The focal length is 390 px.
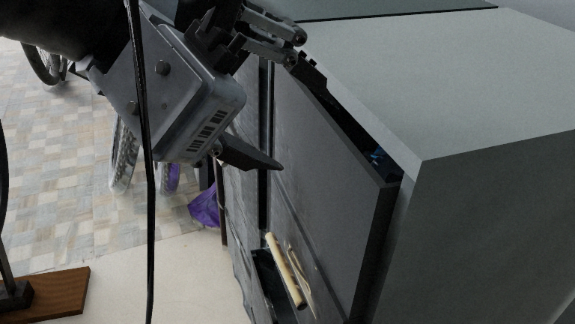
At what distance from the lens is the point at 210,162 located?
135.6 cm

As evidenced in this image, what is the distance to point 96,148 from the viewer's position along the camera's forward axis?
1603 millimetres

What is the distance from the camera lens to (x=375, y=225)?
1.068 feet

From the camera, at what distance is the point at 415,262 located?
0.354 metres

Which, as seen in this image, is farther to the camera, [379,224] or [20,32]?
[379,224]

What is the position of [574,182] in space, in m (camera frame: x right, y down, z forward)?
(0.275, 0.020, 0.370)

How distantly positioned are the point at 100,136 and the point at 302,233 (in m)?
1.443

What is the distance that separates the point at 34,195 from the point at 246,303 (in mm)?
883

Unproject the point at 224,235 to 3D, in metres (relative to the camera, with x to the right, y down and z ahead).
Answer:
(-0.188, 0.222, 1.161)

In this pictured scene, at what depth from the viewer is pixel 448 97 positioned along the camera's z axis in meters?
0.351

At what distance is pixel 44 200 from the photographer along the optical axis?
134.5 centimetres

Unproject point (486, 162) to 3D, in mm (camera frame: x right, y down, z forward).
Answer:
(154, 0, 299)

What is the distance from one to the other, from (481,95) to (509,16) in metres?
0.304

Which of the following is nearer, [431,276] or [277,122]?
[431,276]

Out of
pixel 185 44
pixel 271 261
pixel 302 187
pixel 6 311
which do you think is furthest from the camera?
pixel 6 311

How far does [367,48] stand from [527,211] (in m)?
0.237

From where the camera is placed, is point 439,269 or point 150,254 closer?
point 150,254

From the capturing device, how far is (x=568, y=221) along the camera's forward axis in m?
0.418

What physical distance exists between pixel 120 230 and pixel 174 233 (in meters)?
0.175

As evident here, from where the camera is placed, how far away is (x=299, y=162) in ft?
1.568

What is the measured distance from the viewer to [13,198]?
1348 millimetres

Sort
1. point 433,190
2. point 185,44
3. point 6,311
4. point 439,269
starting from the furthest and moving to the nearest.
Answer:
point 6,311 → point 439,269 → point 433,190 → point 185,44

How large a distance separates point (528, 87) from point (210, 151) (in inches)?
12.57
